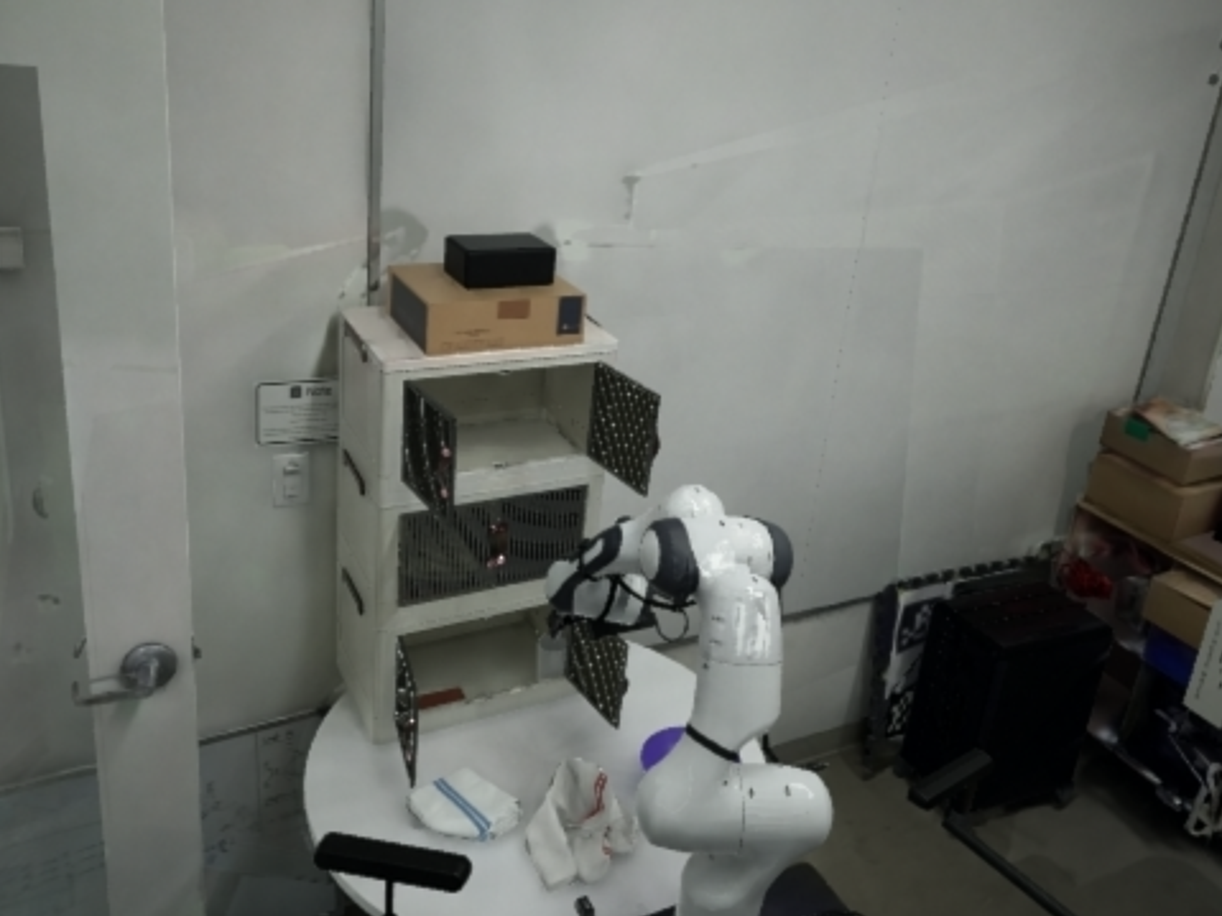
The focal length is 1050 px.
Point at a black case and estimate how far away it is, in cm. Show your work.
Position in the image: (511, 256)
Opposite edges: (444, 263), (555, 258)
Apparent size = sqrt((555 - 444)^2 + (263 - 258)^2) = 111 px
Actual size ≈ 20.8 cm
Distance from the camera = focal length * actual size / apparent size = 1050 * 20.8 / 111 = 196.8 cm
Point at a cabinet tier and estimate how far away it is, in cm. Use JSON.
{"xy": [539, 419], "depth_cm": 233.2}
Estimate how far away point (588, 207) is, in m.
2.245
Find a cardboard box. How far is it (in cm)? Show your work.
Position in the image: (455, 320)
Opposite edges: (385, 310), (586, 310)
Apparent size = 586 - 385 = 201 px
Actual size ≈ 39.0 cm
Distance from the camera = focal length * actual size / apparent size = 1050 * 39.0 / 201 = 203.7 cm
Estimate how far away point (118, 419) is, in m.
1.695
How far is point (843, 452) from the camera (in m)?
2.846
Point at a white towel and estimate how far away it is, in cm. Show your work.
Position in the image: (447, 799)
Opposite edges: (428, 784), (503, 834)
Apparent size = sqrt((503 - 428)^2 + (834 - 784)^2) = 90 px
Actual size ≈ 16.7 cm
Distance from the camera = focal length * actual size / apparent size = 1050 * 16.7 / 90 = 194.8 cm
